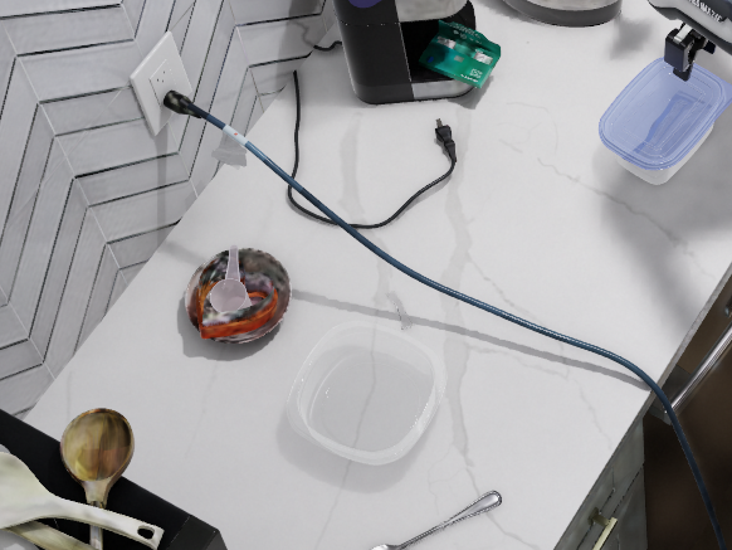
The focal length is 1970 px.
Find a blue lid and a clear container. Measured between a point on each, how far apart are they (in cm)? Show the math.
Blue lid: pixel (625, 117), depth ~ 242.5 cm
Clear container: pixel (377, 378), depth ~ 234.6 cm
Offset in the image plane ~ 43.5 cm
Depth offset = 242.5 - 234.6 = 7.9 cm
Total distance = sqrt(offset in the image plane**2 + depth offset**2) = sqrt(43.5**2 + 7.9**2) = 44.2 cm
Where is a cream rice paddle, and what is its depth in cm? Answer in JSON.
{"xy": [13, 493], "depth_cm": 191.9}
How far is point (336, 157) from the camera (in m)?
2.53
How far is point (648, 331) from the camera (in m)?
2.34
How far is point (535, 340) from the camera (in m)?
2.35
